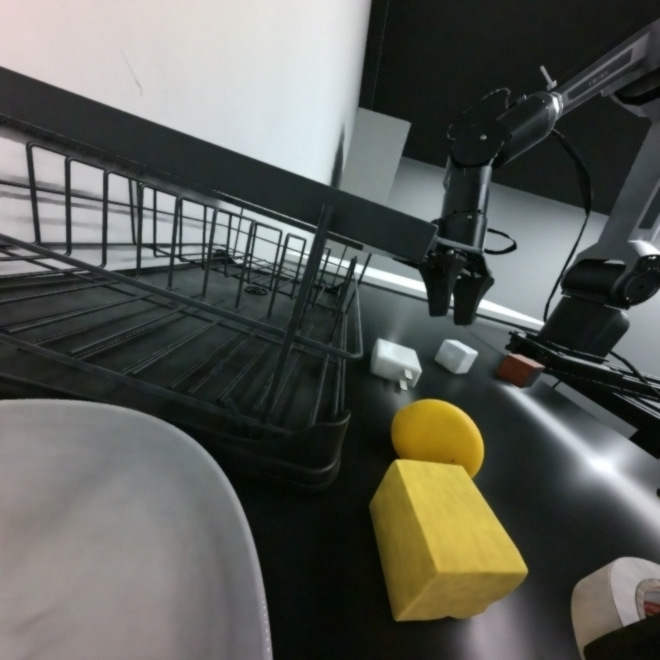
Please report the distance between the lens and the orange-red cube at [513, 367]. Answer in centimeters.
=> 29.7
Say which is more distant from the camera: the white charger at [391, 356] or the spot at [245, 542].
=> white charger at [391, 356]
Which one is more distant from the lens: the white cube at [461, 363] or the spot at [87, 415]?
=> white cube at [461, 363]
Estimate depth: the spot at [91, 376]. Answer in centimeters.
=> 11.9
